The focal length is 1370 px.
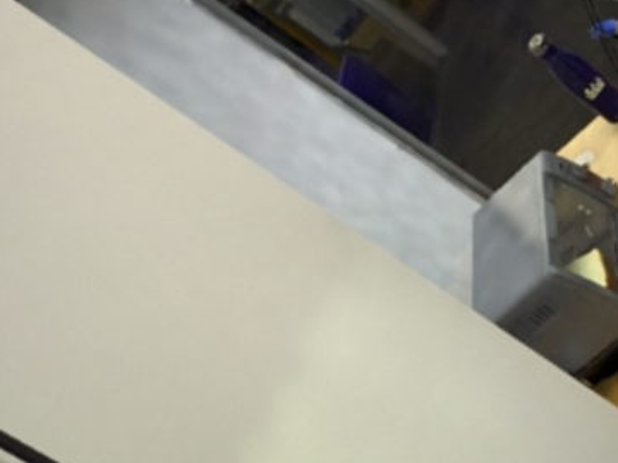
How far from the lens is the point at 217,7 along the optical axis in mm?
2722

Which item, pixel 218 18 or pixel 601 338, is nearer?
pixel 601 338

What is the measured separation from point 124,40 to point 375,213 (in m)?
0.56

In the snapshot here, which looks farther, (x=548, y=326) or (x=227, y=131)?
(x=227, y=131)

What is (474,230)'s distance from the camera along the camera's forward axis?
2.51 m

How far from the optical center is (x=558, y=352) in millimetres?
2241

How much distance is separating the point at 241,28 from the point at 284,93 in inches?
6.46

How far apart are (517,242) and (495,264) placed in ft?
0.19

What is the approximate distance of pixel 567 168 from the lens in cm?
244.5

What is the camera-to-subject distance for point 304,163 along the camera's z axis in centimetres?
257.1

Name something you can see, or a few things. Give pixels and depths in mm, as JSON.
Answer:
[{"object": "dark blue bottle", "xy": [598, 93], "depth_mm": 2818}]

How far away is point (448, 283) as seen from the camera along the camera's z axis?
2.60 m

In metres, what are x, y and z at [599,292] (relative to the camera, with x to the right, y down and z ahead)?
(0.467, 0.098, 2.165)

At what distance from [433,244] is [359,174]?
0.20 metres

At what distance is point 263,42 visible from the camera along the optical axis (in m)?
2.75

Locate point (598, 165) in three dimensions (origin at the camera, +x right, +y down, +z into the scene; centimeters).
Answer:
(60.7, -13.9, 282.8)

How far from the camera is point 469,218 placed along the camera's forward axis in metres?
2.81

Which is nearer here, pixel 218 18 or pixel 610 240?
pixel 610 240
